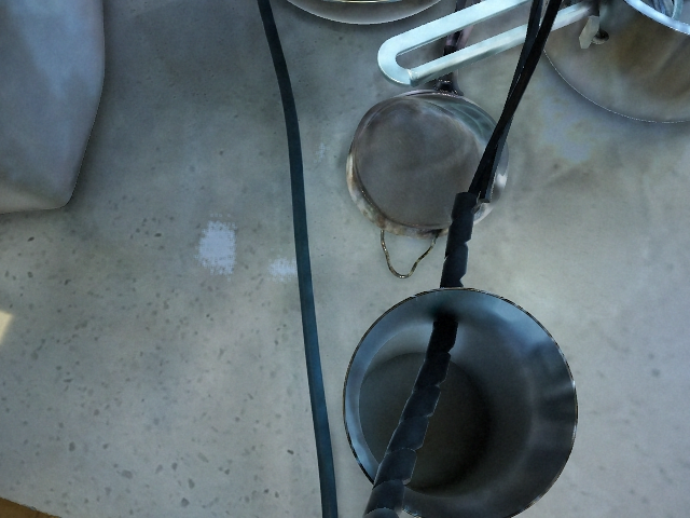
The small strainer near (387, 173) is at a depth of 373 mm.
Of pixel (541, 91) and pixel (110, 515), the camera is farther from pixel (541, 91).
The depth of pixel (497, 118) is 420 mm.
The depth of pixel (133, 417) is 373 mm.
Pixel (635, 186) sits 404 mm from the camera.
